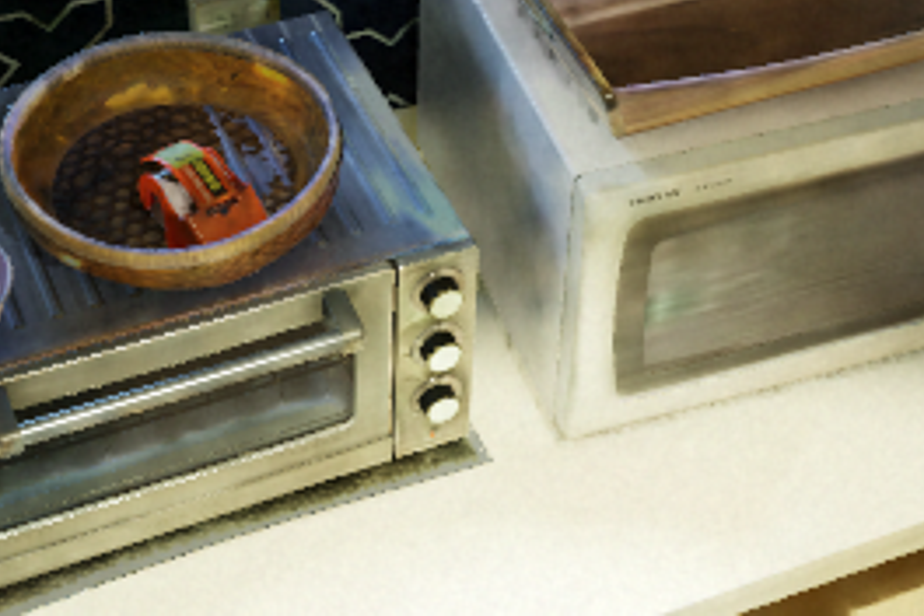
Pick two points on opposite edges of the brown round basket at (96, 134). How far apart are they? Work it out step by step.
Real size ≈ 25.6 cm
Edge pixels: (0, 161), (343, 161)
Size in the image = 343 - 0 = 343 px
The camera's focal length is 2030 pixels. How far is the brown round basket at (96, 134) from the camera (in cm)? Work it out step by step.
Distance = focal length × real size / size in the image = 2030 × 25.6 / 343 = 151.5 cm
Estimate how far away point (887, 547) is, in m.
1.67
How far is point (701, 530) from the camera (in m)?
1.65
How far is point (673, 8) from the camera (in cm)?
167.2
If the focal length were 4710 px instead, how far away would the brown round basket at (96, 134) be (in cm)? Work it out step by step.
Distance = focal length × real size / size in the image = 4710 × 25.6 / 343 = 351.5 cm
